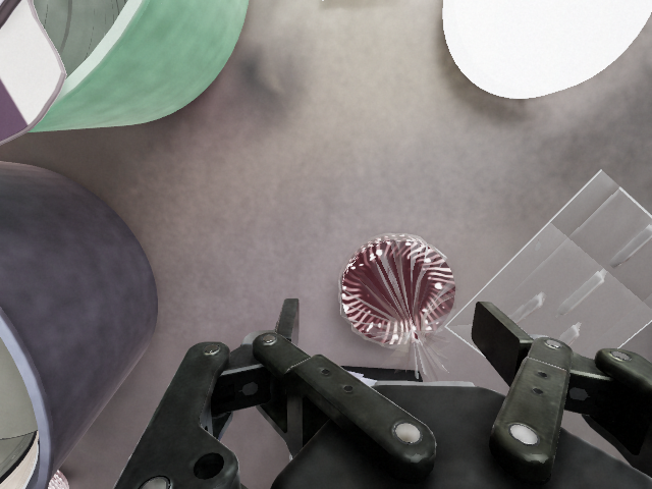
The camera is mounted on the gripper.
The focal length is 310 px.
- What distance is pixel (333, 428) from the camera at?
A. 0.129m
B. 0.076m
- B
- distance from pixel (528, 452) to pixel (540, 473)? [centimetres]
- 0.4cm.
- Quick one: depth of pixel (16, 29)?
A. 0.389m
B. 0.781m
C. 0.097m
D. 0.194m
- D
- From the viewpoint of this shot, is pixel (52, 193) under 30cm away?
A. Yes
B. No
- B
